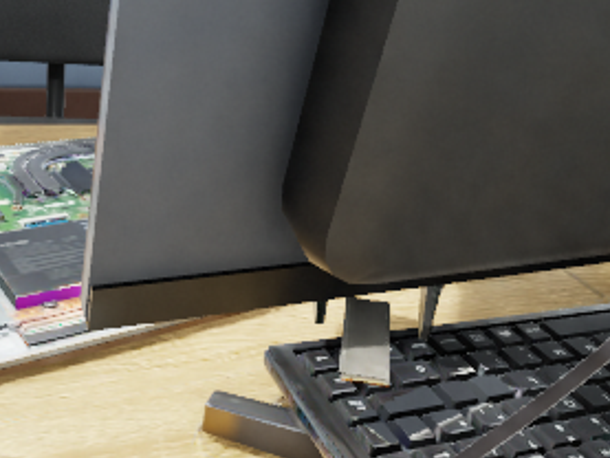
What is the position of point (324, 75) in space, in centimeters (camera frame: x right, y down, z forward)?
(0.5, -4.1, 22.6)

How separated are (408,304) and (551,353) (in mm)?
106

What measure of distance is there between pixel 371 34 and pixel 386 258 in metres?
0.07

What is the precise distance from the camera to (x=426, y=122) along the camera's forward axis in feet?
0.73

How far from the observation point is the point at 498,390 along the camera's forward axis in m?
0.39

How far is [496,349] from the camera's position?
0.43 m

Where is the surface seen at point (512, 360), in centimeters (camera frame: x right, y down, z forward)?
(9.8, 6.1, 41.4)

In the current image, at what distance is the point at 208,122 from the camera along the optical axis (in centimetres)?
23.2

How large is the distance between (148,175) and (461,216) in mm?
91

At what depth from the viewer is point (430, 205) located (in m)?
0.24

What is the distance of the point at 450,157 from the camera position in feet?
0.77

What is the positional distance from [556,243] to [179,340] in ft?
0.75

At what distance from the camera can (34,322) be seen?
0.42m

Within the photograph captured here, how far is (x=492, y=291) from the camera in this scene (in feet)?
1.76

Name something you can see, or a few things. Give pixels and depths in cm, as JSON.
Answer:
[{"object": "black laptop battery", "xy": [18, 252], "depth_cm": 46.9}]
